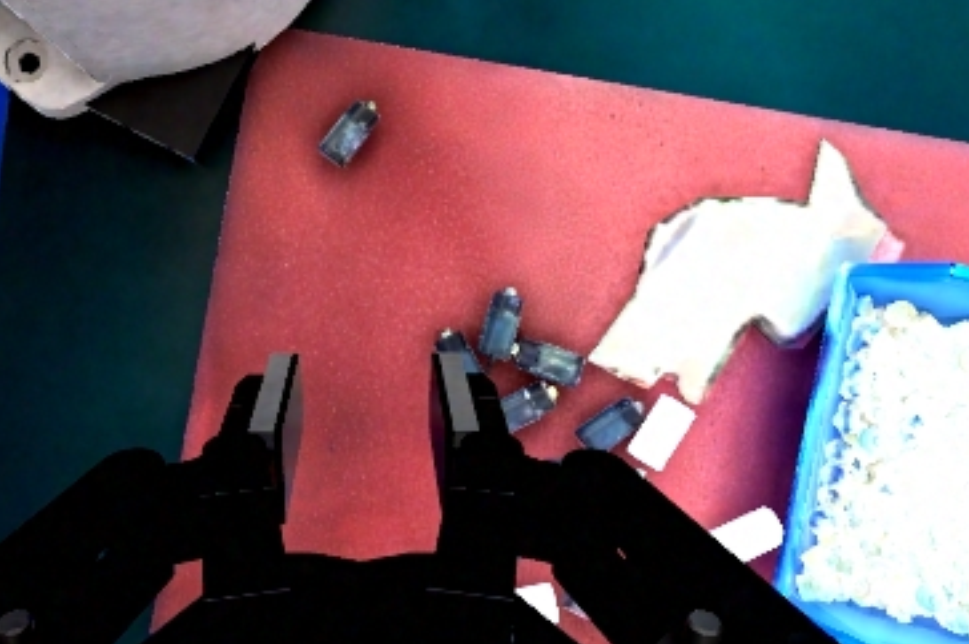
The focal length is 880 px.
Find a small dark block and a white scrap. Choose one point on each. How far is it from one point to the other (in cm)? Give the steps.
Small dark block: pixel (600, 437), depth ~ 31.6 cm
White scrap: pixel (842, 235), depth ~ 32.6 cm
Gap in the image plane ~ 11.8 cm
Depth gap = 32.6 - 31.6 = 1.0 cm
Distance = sqrt(gap in the image plane**2 + depth gap**2) = sqrt(11.8**2 + 1.0**2) = 11.8 cm
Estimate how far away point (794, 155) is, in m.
0.332
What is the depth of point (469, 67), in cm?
33.8
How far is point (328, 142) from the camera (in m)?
0.327
